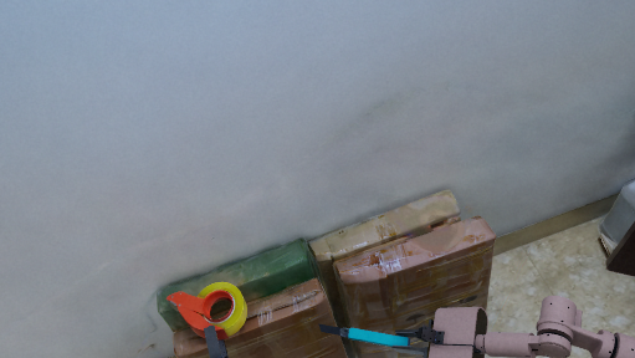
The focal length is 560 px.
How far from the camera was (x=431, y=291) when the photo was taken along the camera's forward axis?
156.3 cm

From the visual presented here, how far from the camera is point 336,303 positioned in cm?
165.7

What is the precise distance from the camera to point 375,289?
4.823ft

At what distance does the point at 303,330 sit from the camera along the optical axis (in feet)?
4.846

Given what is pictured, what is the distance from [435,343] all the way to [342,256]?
389 millimetres

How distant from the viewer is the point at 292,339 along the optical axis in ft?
4.887

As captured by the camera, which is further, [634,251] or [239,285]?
[634,251]

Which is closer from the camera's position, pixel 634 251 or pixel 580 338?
pixel 580 338

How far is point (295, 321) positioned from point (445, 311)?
0.412 m

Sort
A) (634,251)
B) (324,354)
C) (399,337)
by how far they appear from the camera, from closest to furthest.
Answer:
(399,337)
(324,354)
(634,251)

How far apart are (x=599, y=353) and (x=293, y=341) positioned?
741 millimetres

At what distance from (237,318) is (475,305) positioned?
2.445 ft

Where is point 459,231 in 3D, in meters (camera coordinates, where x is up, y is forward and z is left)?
(-0.138, 1.476, -0.364)

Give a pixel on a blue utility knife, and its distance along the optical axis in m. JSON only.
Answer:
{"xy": [362, 337], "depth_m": 1.273}

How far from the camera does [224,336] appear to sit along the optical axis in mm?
1340

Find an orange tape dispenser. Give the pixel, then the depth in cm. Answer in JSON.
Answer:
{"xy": [189, 303], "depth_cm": 135.3}

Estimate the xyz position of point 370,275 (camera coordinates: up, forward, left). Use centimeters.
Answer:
(-24.5, 142.7, -13.4)

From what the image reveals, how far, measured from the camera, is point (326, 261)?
1.479 metres

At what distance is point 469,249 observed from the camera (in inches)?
57.44
